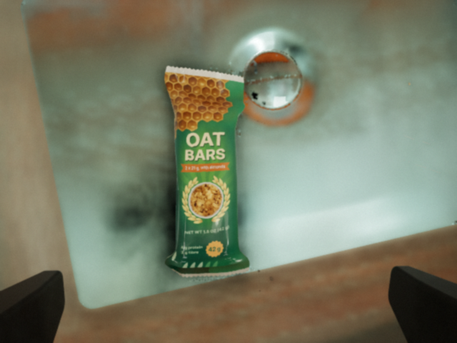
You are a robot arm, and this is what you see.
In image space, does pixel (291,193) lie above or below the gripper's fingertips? Pixel (291,193) appears above the gripper's fingertips in the photo.
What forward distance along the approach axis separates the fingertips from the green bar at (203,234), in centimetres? Close to 15.1 cm.
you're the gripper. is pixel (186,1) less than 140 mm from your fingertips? No.
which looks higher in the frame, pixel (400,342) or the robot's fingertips The robot's fingertips are higher in the frame.
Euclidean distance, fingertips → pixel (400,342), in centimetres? About 18.2 cm from pixel (400,342).
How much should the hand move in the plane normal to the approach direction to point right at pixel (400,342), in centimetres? It's 10.8 cm to the right and 10.1 cm down.
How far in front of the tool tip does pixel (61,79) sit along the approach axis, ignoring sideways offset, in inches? 7.7 in from the fingertips.
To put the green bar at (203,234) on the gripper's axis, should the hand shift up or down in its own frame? Go down.
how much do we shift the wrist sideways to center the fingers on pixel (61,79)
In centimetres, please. From here, 10.0 cm to the left.
